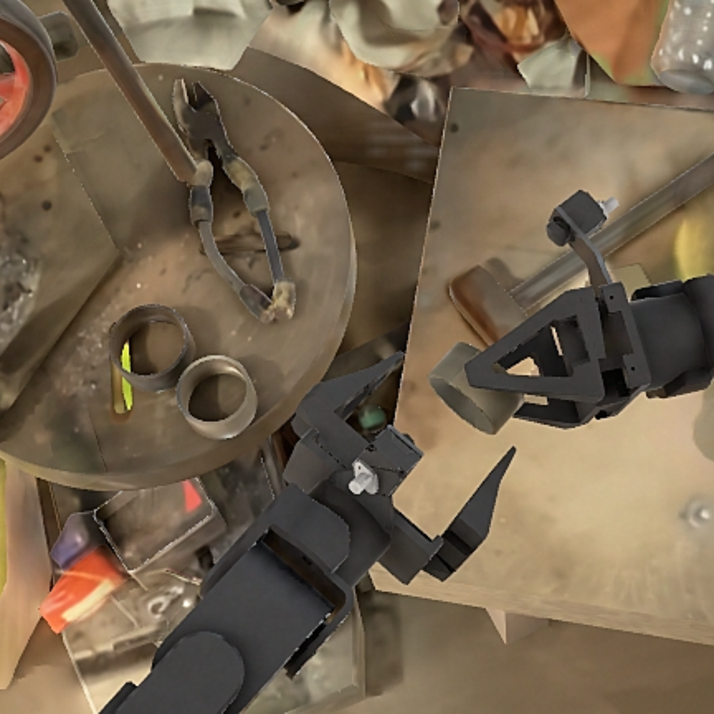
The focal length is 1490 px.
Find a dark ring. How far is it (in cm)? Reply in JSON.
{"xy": [123, 333], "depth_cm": 113.9}
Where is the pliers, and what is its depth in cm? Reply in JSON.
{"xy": [197, 124], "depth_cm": 119.9}
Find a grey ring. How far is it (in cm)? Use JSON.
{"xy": [445, 377], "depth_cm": 91.0}
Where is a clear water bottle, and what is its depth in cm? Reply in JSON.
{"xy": [680, 53], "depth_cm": 145.7}
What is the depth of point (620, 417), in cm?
133.9
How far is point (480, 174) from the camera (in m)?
1.46
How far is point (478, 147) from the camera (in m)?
1.47
